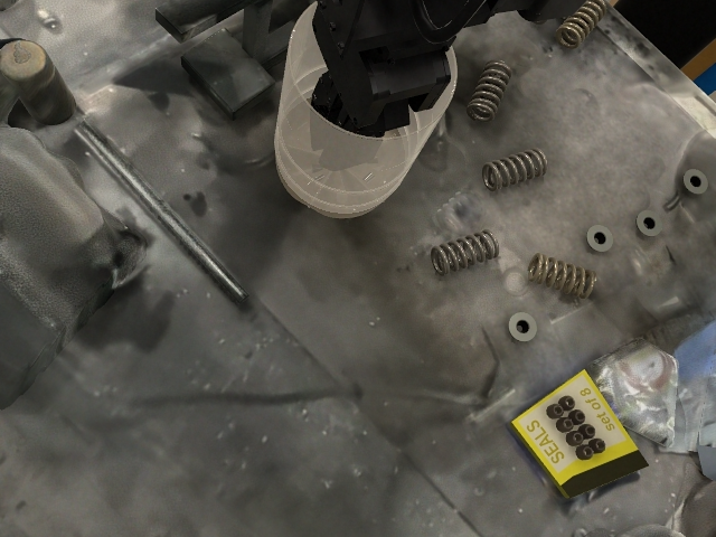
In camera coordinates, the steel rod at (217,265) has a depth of 570 millimetres.
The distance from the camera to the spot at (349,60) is 431 millimetres.
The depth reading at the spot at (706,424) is 603 millimetres.
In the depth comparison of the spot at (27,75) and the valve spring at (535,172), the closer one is the spot at (27,75).
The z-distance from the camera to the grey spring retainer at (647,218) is 657 millimetres.
